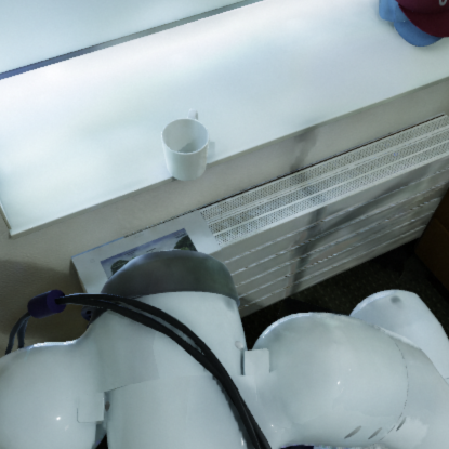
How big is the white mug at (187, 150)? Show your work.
Actual span ≈ 12.2 cm
Edges: (181, 118), (193, 179)
Span in pixels = √((193 - 181)² + (179 - 118)²) = 62 px
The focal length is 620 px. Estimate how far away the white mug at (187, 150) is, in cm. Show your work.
Depth = focal length × actual span / span in pixels = 620 × 12.2 / 62 = 122.0 cm
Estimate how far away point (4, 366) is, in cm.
44.0
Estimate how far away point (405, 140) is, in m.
1.588
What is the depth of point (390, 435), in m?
0.501
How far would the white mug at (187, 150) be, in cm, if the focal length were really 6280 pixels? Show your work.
Depth = focal length × actual span / span in pixels = 6280 × 12.2 / 62 = 1235.7 cm
